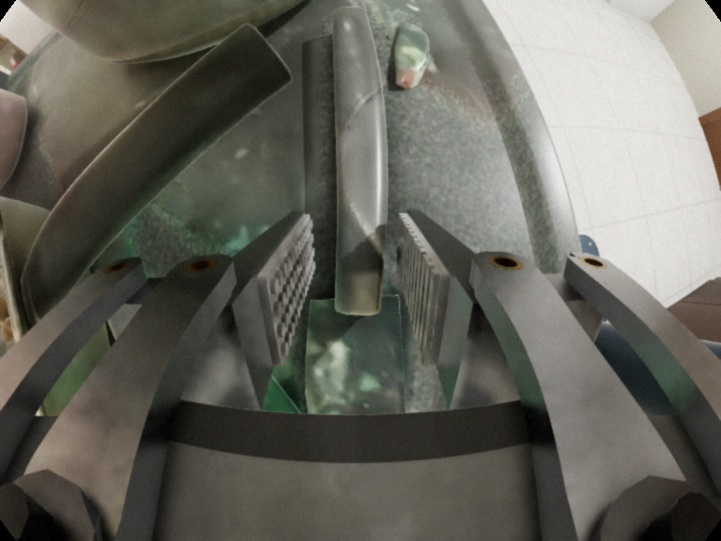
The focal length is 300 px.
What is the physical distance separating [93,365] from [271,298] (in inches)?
5.07

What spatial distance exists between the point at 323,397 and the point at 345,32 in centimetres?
16.1

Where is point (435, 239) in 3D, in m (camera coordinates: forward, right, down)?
(0.070, 0.018, -0.007)

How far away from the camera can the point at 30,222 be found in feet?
0.279

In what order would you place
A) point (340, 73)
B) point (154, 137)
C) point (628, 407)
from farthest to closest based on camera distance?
point (340, 73), point (154, 137), point (628, 407)

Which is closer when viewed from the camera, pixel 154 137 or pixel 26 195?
pixel 154 137

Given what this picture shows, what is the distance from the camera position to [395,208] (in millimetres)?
125

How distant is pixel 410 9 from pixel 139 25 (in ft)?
0.466

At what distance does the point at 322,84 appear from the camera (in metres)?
0.126

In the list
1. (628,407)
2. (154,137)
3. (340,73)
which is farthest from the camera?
(340,73)

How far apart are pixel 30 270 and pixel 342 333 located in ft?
0.428

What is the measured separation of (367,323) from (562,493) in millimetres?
108

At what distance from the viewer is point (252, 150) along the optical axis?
0.125 metres

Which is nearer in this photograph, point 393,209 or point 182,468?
point 182,468

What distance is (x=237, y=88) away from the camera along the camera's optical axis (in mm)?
61

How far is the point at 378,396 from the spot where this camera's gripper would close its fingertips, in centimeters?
6.5

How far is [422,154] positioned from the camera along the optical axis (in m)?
0.126

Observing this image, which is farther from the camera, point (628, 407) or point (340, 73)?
point (340, 73)

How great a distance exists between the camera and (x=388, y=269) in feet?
0.410

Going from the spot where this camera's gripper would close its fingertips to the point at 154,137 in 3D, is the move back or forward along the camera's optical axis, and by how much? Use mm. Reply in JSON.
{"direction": "back", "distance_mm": 43}

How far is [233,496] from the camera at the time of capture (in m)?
0.016

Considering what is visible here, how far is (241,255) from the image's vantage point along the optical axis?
6.1cm

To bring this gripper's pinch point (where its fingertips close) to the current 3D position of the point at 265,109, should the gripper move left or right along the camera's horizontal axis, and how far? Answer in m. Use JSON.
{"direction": "left", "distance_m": 0.044}

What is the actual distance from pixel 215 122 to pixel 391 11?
0.450ft

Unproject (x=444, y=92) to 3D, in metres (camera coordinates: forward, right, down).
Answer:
(0.126, 0.041, -0.087)

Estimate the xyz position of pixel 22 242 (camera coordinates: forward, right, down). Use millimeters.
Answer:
(74, -154, -13)

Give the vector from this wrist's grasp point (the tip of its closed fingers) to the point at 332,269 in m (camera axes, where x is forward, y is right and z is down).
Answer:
(0.019, -0.010, 0.009)
